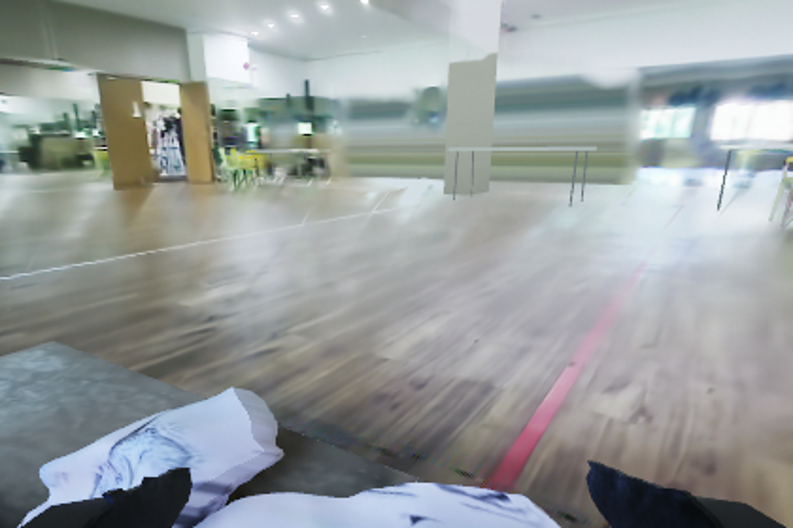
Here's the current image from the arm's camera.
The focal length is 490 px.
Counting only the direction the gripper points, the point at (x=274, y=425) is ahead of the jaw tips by thirty-six centimetres.
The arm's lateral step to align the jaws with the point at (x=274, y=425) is ten centimetres left.
